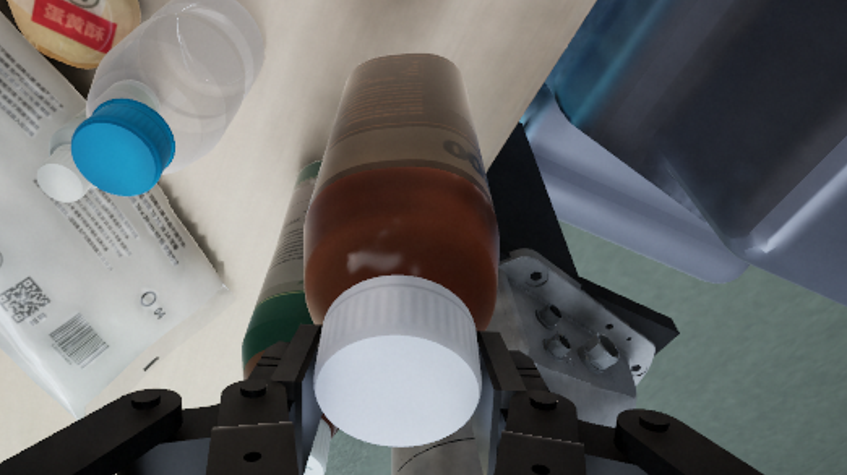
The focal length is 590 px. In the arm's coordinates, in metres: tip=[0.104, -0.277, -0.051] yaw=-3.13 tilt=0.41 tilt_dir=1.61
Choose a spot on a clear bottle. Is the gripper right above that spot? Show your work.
Clear bottle: at (200, 49)
Spot straight below the gripper: (398, 356)
Offset right in the image: about -0.093 m
Offset up in the image: about 0.028 m
Image right, in the arm's axes = (cos(yaw), sin(yaw)) = (cos(-3.13), sin(-3.13)) = (-1.000, -0.012)
Image up, in the arm's axes = (-sin(yaw), cos(yaw)) = (0.012, -1.000)
Move = offset right * image right + offset up * image up = -0.093 * (-1.000, -0.012) + 0.028 * (0.012, -1.000) = (0.093, -0.027) m
Goal = tip + move = (0.104, -0.277) + (0.093, -0.027) = (0.197, -0.304) m
Distance to move = sqrt(0.093^2 + (-0.027)^2) = 0.097 m
Lined up (within 0.02 m)? 0.097 >= 0.02, so no
